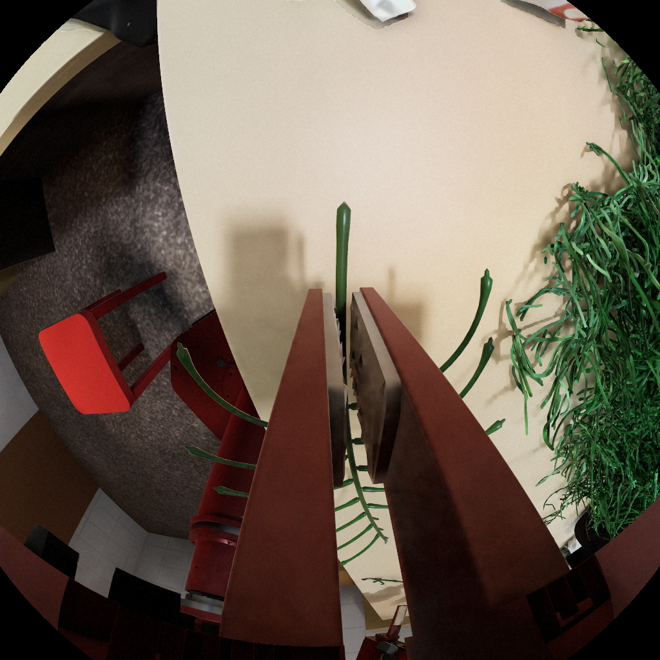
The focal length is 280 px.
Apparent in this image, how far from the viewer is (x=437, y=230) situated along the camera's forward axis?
11.8 centimetres

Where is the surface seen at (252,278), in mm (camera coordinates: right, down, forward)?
(-36, -24, 126)

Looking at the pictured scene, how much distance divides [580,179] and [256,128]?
0.181 meters

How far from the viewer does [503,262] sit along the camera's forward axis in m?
0.124

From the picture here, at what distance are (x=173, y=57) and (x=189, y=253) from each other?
909 millimetres

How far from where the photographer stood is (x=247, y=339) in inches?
5.47

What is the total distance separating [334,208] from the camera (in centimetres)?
11.4

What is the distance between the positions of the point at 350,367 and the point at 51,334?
90.1 cm

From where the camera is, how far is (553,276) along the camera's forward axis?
12.4 cm

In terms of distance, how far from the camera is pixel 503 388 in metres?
0.158

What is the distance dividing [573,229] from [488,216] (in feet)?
0.220

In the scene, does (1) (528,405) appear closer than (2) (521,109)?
No

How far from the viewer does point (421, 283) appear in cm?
12.9

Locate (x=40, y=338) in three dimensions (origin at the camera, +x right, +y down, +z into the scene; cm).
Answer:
(-86.0, 2.4, 51.2)

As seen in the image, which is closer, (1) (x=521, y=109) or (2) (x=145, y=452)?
(1) (x=521, y=109)

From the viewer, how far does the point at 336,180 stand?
4.27 inches

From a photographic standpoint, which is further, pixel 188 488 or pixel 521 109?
pixel 188 488
